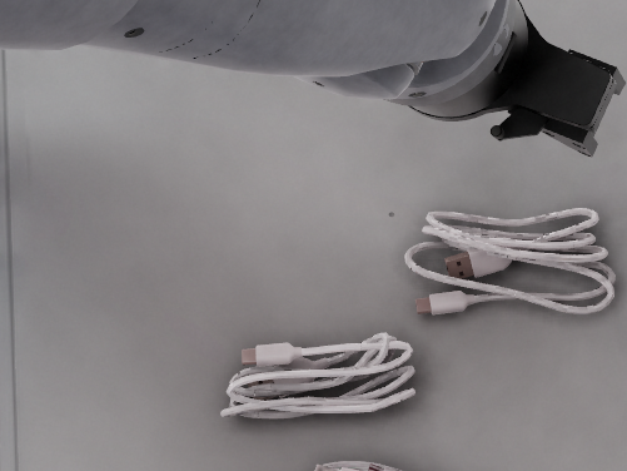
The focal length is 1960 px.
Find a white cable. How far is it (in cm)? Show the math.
Location: (493, 252)
Endpoints: (405, 261), (594, 261)
Apparent span = 594 - 405 = 189 px
Actual span ≈ 9.3 cm
Depth = focal length · actual span / apparent span = 1960 · 9.3 / 189 = 96.4 cm
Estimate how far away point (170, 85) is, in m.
1.040
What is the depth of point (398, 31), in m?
0.640
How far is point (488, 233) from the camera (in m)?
0.986
